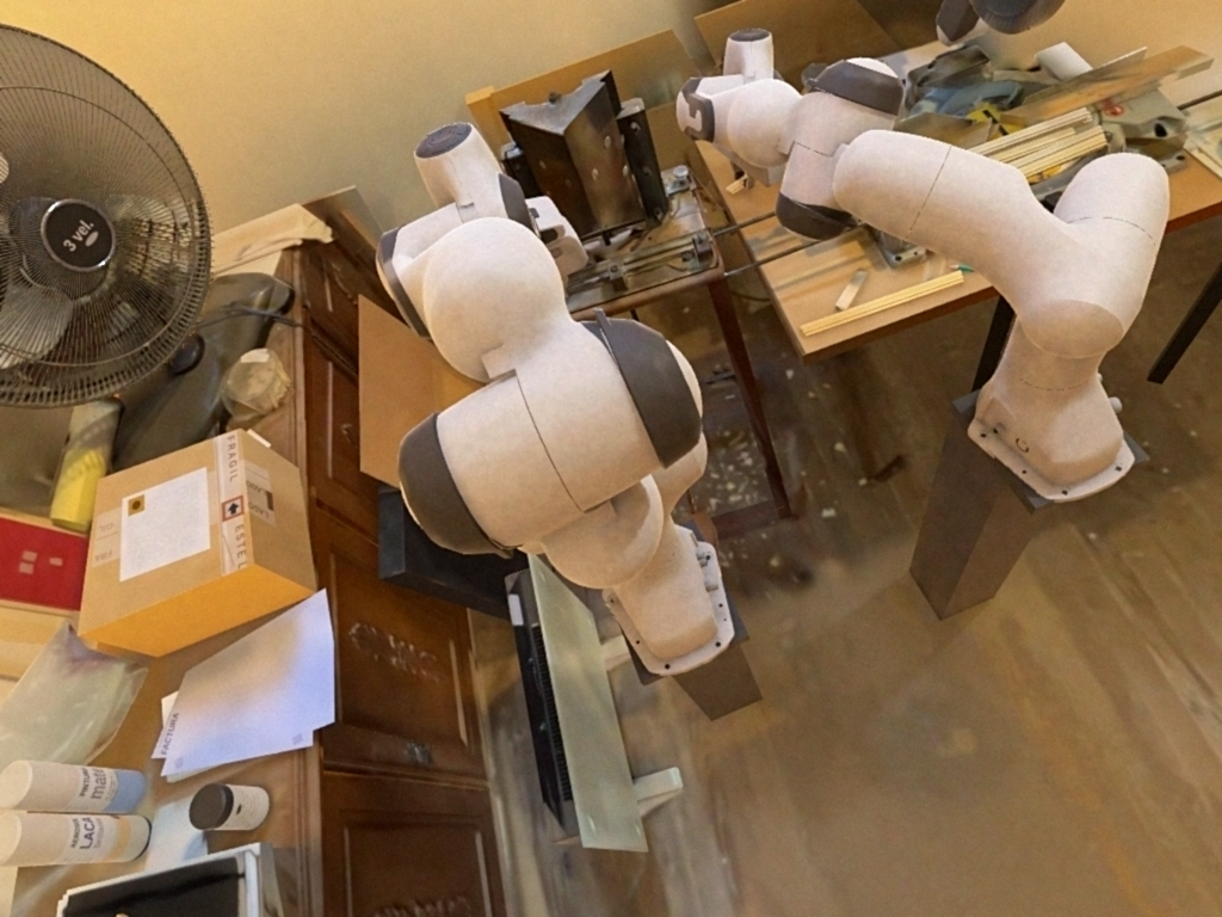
Side to side, the width of the white papers near (242, 688) is about 0.3 m.
The Euclidean distance from the taped cardboard box near (178, 525) to the glass panel heater near (572, 669) measures 0.8 m.
From the viewpoint of this photo, the spray can near (85, 836) is 1.0 m away.
